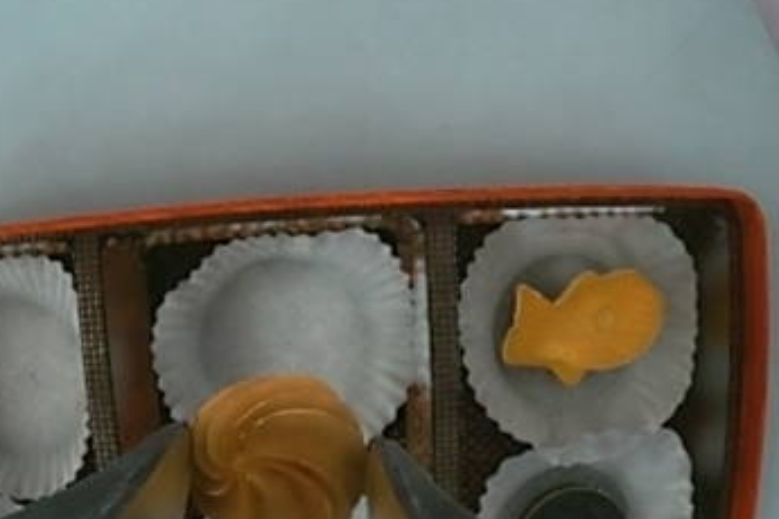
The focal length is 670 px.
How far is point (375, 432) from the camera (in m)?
0.22
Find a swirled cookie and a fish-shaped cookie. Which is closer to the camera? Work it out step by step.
Swirled cookie: at (299, 479), depth ≈ 13.5 cm
Fish-shaped cookie: at (608, 328), depth ≈ 21.2 cm
Depths: 13.5 < 21.2
Closer: swirled cookie
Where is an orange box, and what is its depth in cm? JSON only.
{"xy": [759, 258], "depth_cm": 17.9}
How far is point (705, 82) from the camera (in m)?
0.23
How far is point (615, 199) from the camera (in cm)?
18.6
